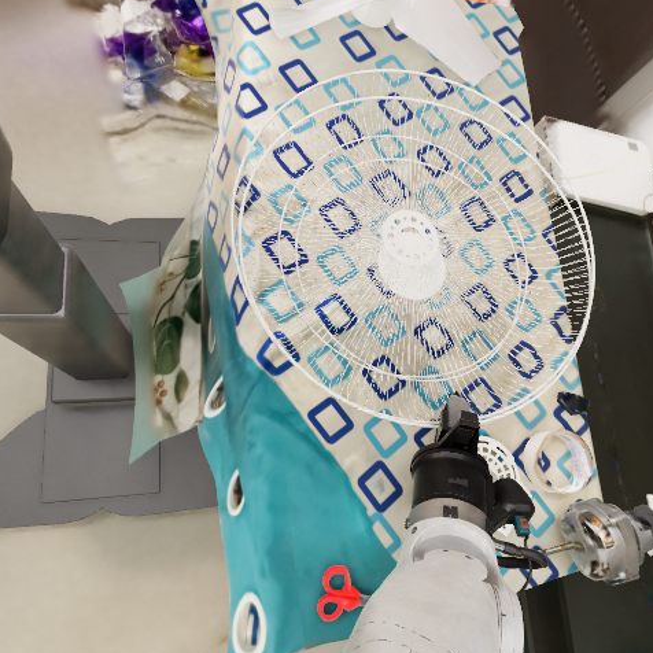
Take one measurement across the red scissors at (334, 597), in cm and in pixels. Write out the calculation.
Real size: about 4.7 cm
Edge pixels: (318, 612), (350, 583)
Size in pixels = sqrt((350 - 318)^2 + (612 - 583)^2) = 43 px
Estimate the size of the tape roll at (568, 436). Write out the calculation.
Real size: about 8.9 cm
Edge pixels: (524, 461), (592, 461)
Size in pixels = 592 - 524 = 68 px
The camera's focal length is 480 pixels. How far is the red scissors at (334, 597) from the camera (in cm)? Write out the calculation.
Depth = focal length * real size / size in pixels = 480 * 4.7 / 43 = 52.5 cm
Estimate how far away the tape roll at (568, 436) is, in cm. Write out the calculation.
Depth = focal length * real size / size in pixels = 480 * 8.9 / 68 = 62.8 cm
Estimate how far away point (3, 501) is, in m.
1.092
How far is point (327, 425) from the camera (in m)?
0.590
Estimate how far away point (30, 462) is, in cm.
112.2
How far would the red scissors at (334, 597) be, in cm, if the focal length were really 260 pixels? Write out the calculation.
Depth = focal length * real size / size in pixels = 260 * 4.7 / 43 = 28.4 cm
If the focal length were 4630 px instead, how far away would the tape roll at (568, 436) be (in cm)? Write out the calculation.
Depth = focal length * real size / size in pixels = 4630 * 8.9 / 68 = 606.0 cm
